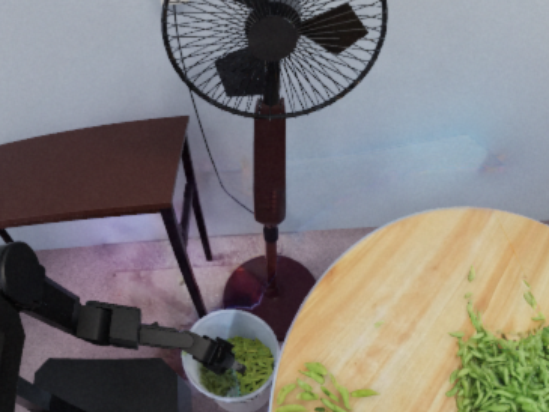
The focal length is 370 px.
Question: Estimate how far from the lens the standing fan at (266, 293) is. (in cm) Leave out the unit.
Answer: 152.6

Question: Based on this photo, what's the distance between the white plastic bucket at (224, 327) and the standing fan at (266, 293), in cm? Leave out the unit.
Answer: 33.8

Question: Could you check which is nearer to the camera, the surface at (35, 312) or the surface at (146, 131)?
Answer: surface at (35, 312)

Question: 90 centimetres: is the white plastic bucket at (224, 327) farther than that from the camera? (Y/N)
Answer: Y.

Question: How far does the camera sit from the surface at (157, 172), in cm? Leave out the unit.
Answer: 103.7

